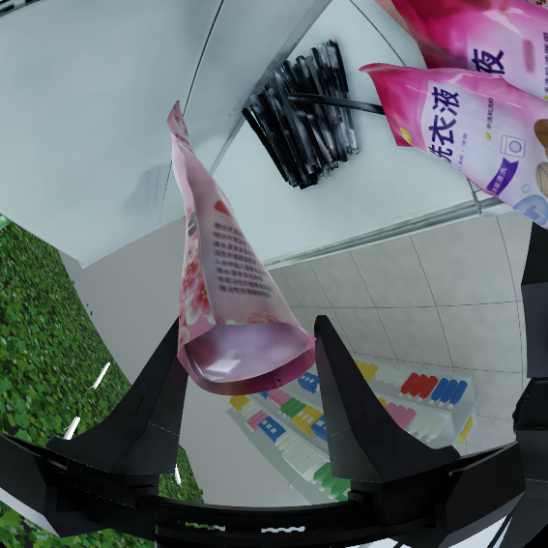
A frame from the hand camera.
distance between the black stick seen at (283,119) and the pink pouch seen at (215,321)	13 inches
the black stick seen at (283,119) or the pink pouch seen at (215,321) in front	The pink pouch
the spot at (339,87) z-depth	10 inches
